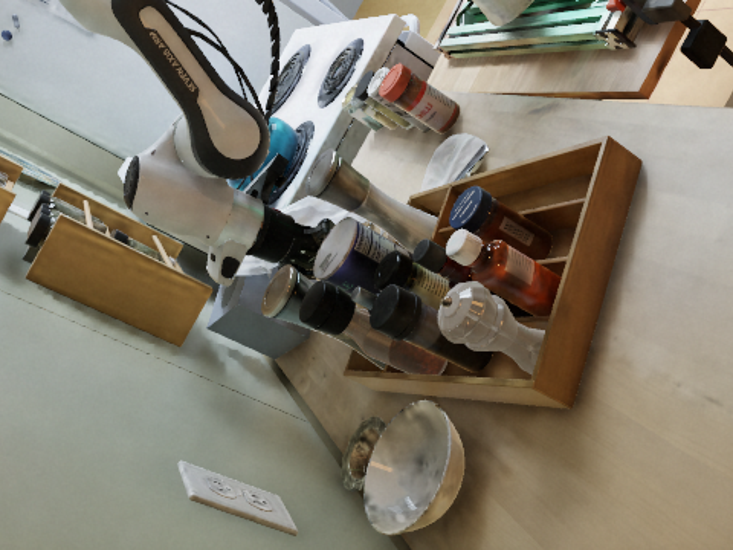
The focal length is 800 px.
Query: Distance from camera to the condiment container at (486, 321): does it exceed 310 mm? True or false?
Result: true
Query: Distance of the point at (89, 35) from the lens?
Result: approx. 2230 mm
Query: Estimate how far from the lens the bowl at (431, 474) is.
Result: approx. 843 mm
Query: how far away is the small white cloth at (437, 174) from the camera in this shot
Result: approx. 1159 mm
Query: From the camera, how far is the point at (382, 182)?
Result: approx. 1323 mm
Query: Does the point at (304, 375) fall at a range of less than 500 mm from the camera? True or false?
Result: false
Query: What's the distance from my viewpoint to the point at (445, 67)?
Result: approx. 1454 mm
